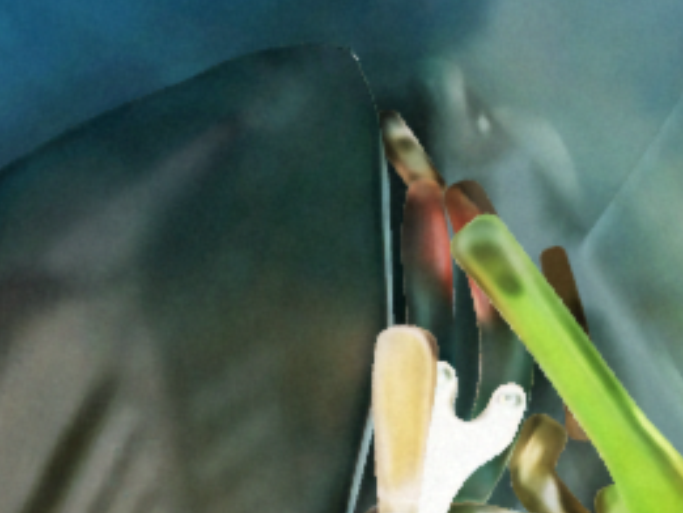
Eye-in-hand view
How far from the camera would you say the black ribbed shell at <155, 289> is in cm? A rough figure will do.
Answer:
30 centimetres
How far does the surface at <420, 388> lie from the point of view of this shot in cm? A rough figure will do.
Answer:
39 centimetres
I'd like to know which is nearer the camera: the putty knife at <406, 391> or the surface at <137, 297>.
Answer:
the surface at <137, 297>
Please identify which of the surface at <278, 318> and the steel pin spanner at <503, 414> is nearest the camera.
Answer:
the surface at <278, 318>
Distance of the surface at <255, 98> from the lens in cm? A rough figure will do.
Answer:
33 centimetres
